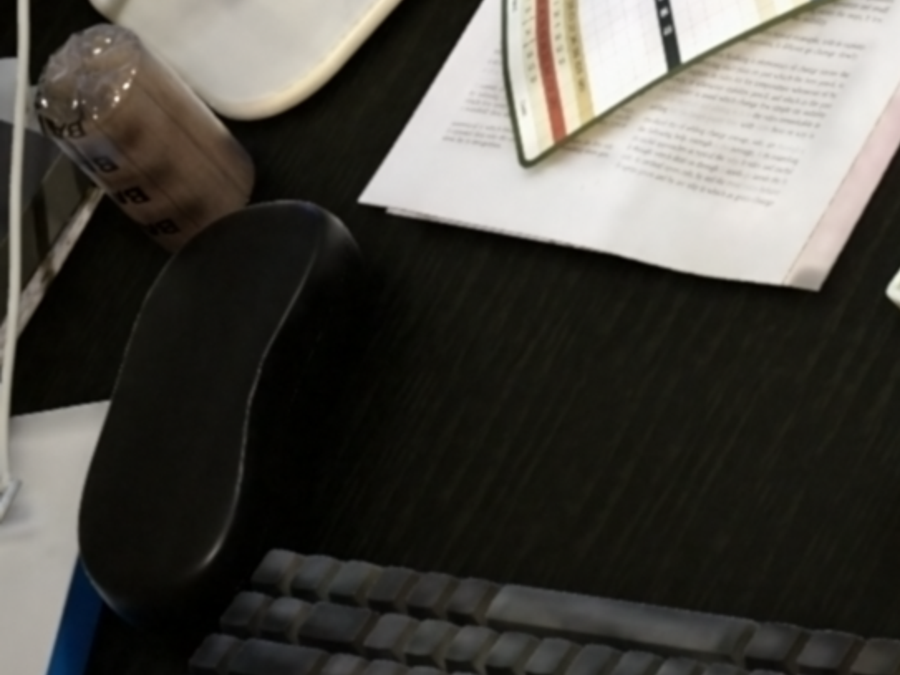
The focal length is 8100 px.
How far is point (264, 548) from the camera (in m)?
2.77
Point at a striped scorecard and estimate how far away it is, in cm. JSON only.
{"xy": [610, 24], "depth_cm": 284.7}
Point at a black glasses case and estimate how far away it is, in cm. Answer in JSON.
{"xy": [156, 481], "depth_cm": 278.3}
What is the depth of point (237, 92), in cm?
294.7
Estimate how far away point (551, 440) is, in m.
2.76
